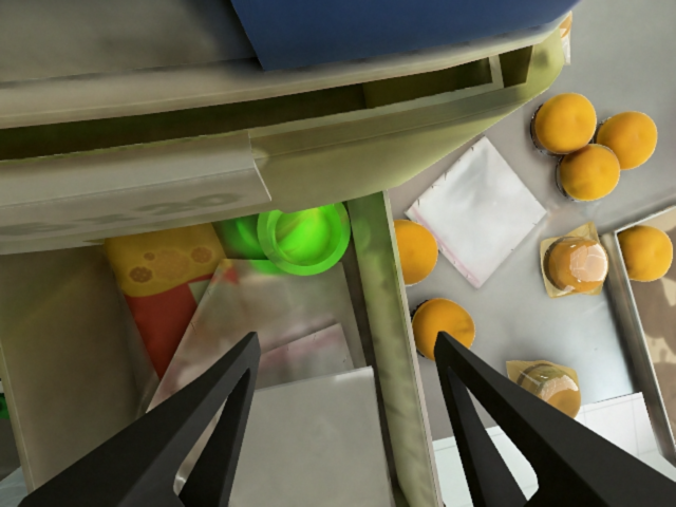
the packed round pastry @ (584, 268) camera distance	37.3cm
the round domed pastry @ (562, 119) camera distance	36.9cm
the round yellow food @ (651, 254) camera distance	38.8cm
